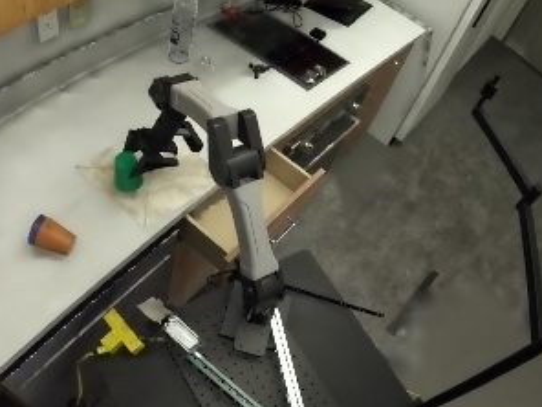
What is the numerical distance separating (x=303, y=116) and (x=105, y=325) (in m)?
0.884

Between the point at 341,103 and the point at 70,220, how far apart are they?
1151mm

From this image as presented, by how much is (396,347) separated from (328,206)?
0.820 metres

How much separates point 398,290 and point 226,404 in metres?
1.499

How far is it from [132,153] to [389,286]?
1.562 meters

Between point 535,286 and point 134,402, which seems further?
point 134,402

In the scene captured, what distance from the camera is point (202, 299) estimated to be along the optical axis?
1.055m

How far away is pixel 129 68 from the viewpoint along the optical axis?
4.718ft

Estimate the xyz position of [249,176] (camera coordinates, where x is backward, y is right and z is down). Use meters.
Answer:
(-0.878, -0.040, -0.051)

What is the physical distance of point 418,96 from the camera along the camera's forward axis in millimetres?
2500

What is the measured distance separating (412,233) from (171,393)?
6.108 feet

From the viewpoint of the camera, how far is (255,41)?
5.503 feet

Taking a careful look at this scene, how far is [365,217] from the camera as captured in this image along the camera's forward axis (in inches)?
96.28

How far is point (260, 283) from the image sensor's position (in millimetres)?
901

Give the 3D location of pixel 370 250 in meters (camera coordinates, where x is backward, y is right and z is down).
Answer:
(-2.322, 0.513, 0.238)

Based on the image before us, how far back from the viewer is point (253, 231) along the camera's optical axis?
872 mm

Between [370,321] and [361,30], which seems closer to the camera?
[361,30]

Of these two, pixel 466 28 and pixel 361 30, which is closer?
pixel 361 30

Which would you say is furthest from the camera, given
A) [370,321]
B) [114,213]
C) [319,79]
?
[370,321]

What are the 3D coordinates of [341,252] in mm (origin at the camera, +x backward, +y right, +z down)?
(-2272, 352, 241)

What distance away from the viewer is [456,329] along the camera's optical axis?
7.063 feet

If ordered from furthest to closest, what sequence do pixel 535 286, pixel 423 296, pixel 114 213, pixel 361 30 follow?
pixel 423 296 > pixel 361 30 > pixel 114 213 > pixel 535 286

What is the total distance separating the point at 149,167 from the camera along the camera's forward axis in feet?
3.504
